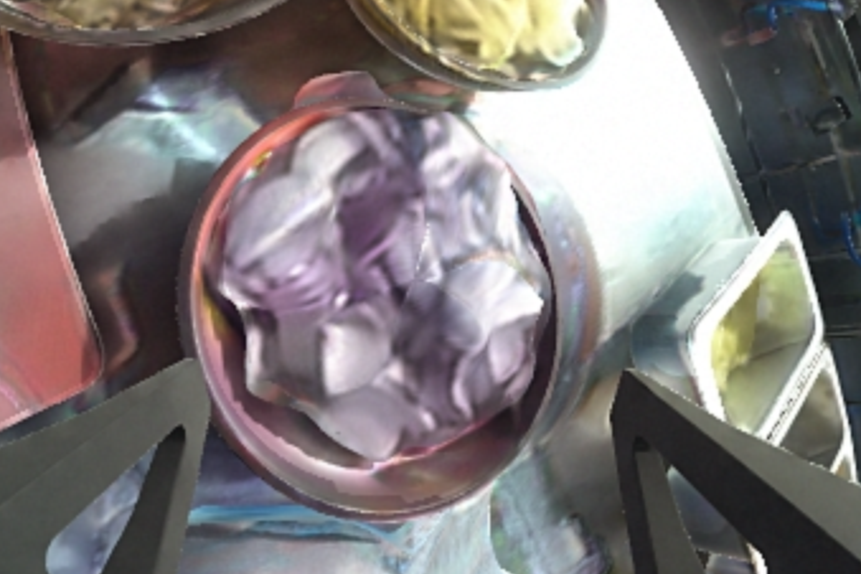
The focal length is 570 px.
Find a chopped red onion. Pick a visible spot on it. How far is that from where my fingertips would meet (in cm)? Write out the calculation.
Where the fingertips would meet: at (410, 390), depth ≈ 11.8 cm
Chopped red onion: at (382, 313), depth ≈ 22.3 cm
Forward = object depth - fingertip depth = 22.3 - 11.8 = 10.5 cm
Right of the fingertips ≈ -1.3 cm
Down from the fingertips ≈ -1.2 cm
Distance = sqrt(forward^2 + right^2 + down^2) = sqrt(10.5^2 + (-1.3)^2 + (-1.2)^2) = 10.6 cm
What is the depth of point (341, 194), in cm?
21.7
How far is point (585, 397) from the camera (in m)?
0.32
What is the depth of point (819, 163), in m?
1.53
